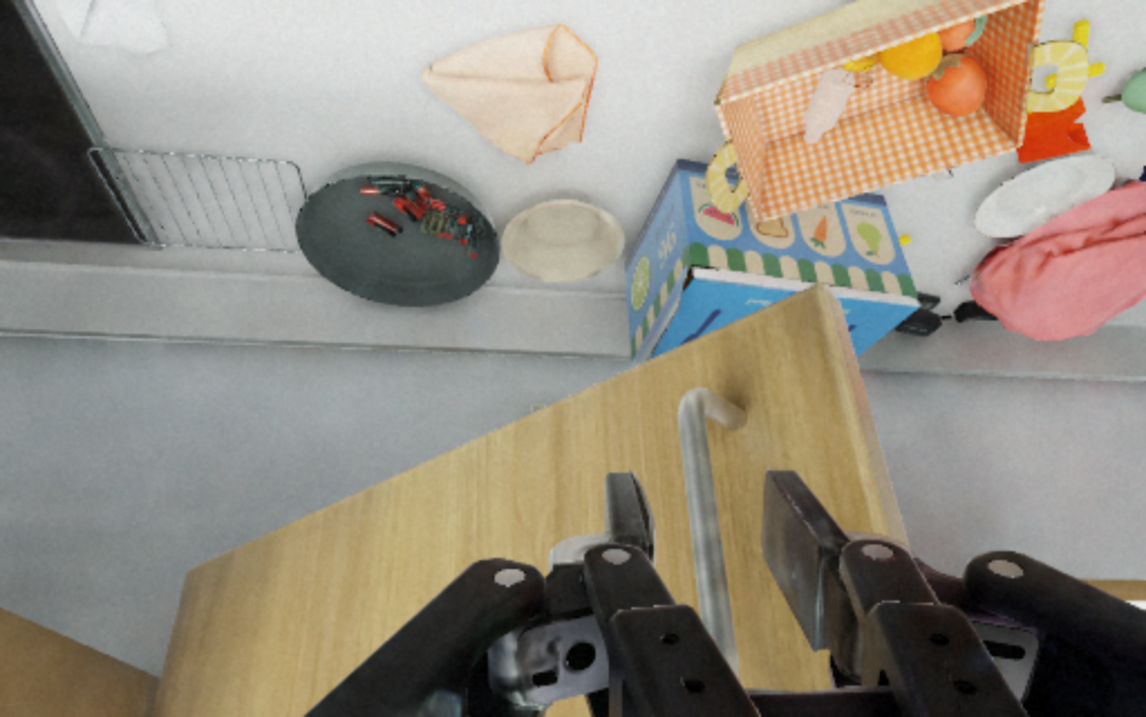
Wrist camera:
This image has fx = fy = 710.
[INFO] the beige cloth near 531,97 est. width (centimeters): 15.5
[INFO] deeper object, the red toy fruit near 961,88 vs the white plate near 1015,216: white plate
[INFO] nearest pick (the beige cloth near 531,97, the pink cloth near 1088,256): beige cloth
